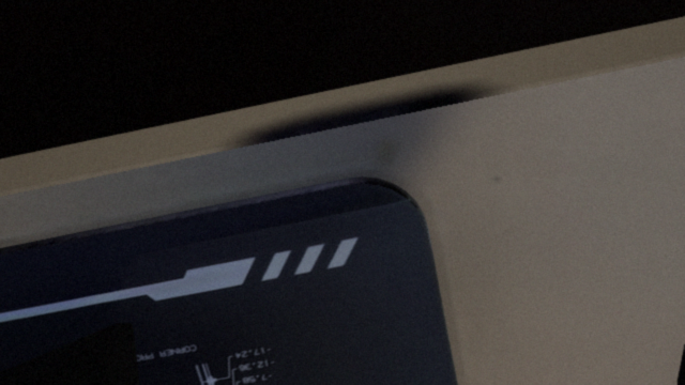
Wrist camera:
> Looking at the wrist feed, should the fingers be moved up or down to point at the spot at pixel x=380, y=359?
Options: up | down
down
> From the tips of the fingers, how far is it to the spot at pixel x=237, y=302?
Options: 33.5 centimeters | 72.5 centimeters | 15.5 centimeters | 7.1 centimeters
7.1 centimeters
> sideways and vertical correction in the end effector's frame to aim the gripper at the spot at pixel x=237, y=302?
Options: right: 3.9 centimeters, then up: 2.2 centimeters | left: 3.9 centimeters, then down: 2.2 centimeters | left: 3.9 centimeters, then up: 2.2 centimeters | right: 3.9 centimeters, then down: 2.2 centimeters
left: 3.9 centimeters, then down: 2.2 centimeters
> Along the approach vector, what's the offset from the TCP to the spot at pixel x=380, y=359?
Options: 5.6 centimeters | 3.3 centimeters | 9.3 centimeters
5.6 centimeters
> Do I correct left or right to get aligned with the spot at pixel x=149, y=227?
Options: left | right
left
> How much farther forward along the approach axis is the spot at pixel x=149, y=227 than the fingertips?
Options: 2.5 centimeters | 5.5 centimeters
5.5 centimeters
